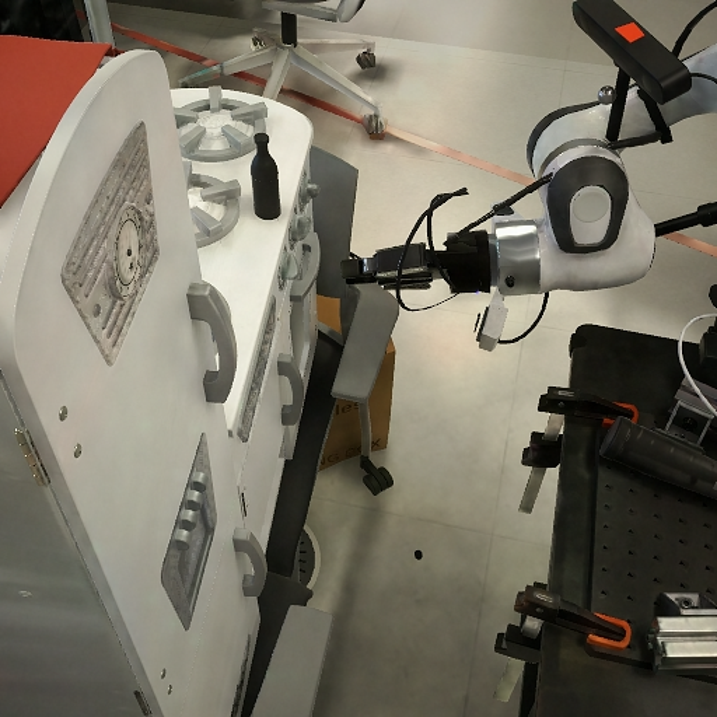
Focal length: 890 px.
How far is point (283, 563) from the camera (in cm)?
127.2
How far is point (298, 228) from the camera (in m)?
1.110
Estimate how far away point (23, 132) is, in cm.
50.1
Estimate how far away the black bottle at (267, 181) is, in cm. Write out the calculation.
Actual size: about 3.0 cm
Opposite edges: (252, 183), (278, 180)
Size in the image = sqrt((278 - 252)^2 + (183 - 180)^2) = 26 px
Distance from the camera = focal length * actual size / size in the image = 890 * 3.0 / 26 = 102.7 cm
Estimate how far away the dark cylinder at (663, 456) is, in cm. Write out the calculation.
Actual size: about 5.2 cm
Opposite edges: (656, 478), (672, 434)
Size in the image = sqrt((672 - 656)^2 + (478 - 434)^2) = 47 px
Distance from the camera = focal length * actual size / size in the image = 890 * 5.2 / 47 = 98.5 cm
